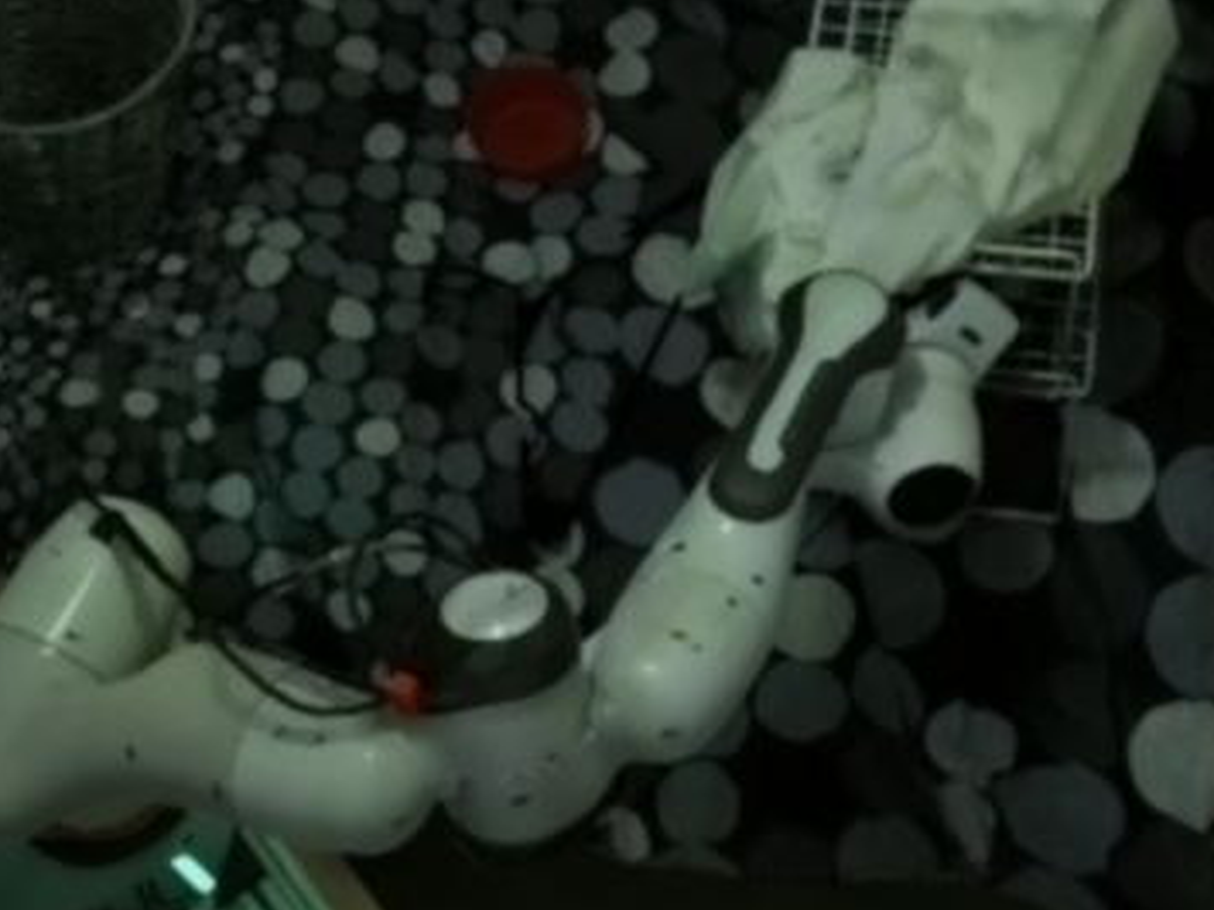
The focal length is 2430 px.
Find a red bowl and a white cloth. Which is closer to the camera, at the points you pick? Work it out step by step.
Red bowl: at (538, 148), depth ~ 240.1 cm
White cloth: at (921, 155), depth ~ 188.0 cm
Comparison: 188.0 < 240.1
Answer: white cloth
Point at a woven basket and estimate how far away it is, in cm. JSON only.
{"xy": [5, 176], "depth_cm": 212.5}
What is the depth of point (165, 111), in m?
2.166
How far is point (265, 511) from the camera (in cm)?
219.5
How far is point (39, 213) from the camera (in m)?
2.190
